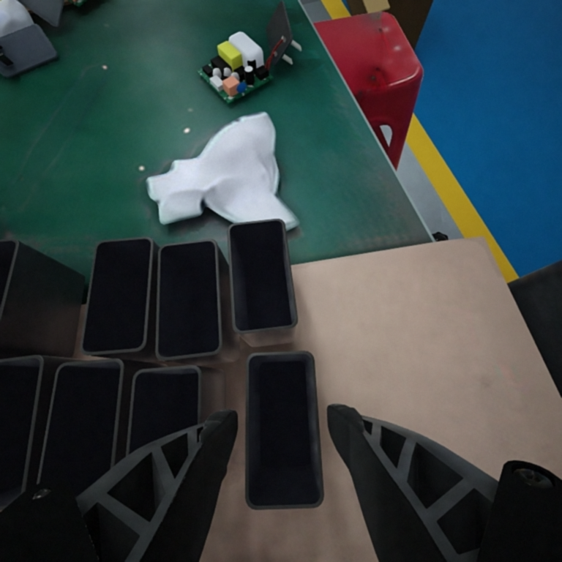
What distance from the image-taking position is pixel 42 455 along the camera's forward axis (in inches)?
4.29

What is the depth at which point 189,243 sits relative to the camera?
0.14 metres

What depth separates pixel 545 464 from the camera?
0.482 ft

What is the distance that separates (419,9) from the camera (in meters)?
1.14

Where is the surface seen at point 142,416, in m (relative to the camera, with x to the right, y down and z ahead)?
(-0.059, 0.057, 0.120)

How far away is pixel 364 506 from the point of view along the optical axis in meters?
0.08

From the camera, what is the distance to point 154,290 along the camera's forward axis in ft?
0.44

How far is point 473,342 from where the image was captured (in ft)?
0.55

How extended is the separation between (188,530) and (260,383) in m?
0.10

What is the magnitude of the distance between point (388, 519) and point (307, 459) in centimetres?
9.7

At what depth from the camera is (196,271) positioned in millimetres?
171

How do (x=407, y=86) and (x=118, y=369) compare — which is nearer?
(x=118, y=369)

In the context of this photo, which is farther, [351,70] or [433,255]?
[351,70]

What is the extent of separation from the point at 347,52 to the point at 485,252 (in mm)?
728

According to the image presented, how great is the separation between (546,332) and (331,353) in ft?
0.49

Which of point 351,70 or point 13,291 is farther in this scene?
point 351,70

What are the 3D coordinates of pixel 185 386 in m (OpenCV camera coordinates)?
(-0.054, 0.059, 0.161)

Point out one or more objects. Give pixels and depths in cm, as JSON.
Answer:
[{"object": "green circuit board", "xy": [230, 80], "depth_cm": 23.4}, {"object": "black housing", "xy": [269, 437], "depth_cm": 15.1}, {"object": "white rag", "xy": [244, 156], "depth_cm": 19.3}]
